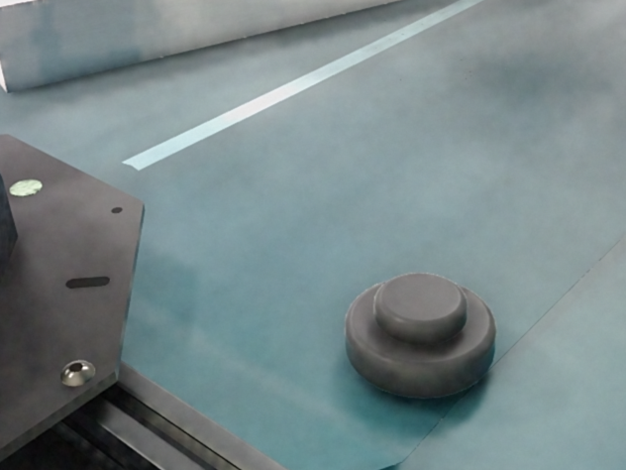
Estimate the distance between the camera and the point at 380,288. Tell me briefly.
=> Maybe 26.6 cm.
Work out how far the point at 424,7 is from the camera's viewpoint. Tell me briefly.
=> 53.9 cm from the camera.
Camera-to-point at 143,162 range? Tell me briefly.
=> Estimated at 38.4 cm.
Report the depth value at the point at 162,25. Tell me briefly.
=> Depth: 47.7 cm.
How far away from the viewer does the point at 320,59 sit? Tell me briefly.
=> The depth is 47.4 cm.
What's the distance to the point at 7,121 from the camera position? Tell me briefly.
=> The point at 7,121 sits about 42.4 cm away.
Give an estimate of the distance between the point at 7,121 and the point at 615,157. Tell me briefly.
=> Roughly 28.1 cm.
